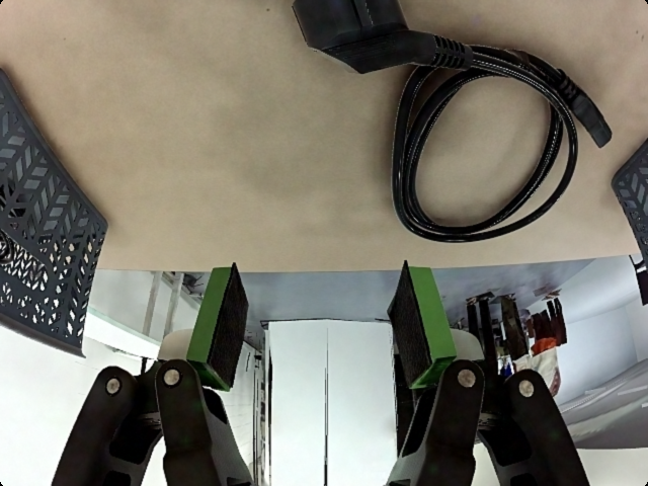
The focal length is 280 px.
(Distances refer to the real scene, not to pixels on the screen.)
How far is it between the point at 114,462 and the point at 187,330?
0.047 m

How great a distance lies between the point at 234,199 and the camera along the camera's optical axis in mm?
199

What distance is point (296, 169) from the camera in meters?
0.175

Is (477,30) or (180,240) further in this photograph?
(180,240)

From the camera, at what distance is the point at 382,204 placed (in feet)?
0.674

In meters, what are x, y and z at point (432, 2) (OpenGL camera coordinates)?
(0.047, 0.105, -0.082)

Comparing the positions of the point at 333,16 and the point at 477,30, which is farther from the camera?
the point at 477,30

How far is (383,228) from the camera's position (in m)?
0.233

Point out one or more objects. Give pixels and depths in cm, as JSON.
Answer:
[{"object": "black coiled cable", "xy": [353, 26], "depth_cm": 6.7}, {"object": "grey plastic basket", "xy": [43, 172], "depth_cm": 14.1}]

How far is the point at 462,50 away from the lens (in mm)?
80

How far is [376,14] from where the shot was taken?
0.064 meters

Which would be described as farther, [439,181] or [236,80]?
[439,181]

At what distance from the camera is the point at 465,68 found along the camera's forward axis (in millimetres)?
85

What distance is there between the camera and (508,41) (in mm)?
90

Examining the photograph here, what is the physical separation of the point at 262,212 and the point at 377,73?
13.5 cm

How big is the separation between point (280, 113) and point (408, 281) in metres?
0.110

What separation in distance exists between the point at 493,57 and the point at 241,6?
113 millimetres

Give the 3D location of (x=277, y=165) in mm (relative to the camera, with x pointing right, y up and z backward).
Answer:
(-29, 50, -171)
